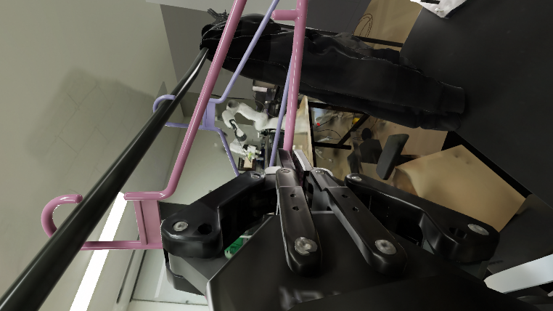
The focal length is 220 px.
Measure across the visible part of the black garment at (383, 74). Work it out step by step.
True size ~ 23.1 cm
Edge pixels: (371, 116), (391, 48)
Apparent size = sqrt((391 - 371)**2 + (116 - 48)**2) = 71 px
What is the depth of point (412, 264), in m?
0.071
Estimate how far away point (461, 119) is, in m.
0.625
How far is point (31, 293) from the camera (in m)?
0.135
